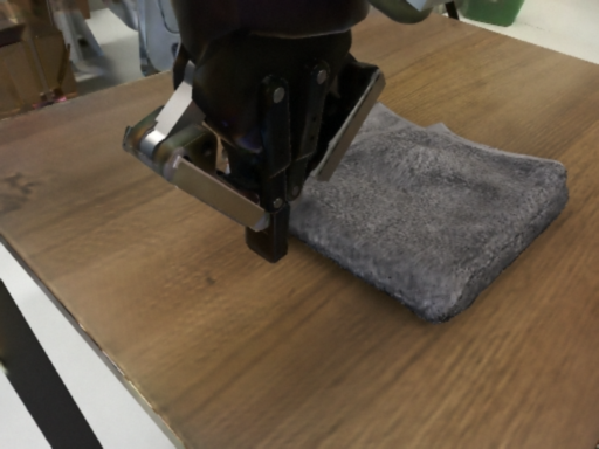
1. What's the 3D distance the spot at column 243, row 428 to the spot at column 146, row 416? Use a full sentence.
The Euclidean distance from the spot at column 243, row 428 to the spot at column 146, row 416 measures 32.5 inches.
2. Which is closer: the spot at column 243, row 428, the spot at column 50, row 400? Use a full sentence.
Of the spot at column 50, row 400 and the spot at column 243, row 428, the one nearer the lens is the spot at column 243, row 428.
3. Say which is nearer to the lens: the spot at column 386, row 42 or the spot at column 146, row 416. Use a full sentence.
Looking at the spot at column 386, row 42 and the spot at column 146, row 416, what sits nearer the lens is the spot at column 386, row 42.
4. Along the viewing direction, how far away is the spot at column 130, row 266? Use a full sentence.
The camera is separated from the spot at column 130, row 266 by 11.1 inches.
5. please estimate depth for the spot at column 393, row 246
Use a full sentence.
From the lens, the spot at column 393, row 246 is about 10.8 inches away.
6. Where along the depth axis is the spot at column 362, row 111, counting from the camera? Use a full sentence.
From where the picture was taken, the spot at column 362, row 111 is about 9.1 inches away.
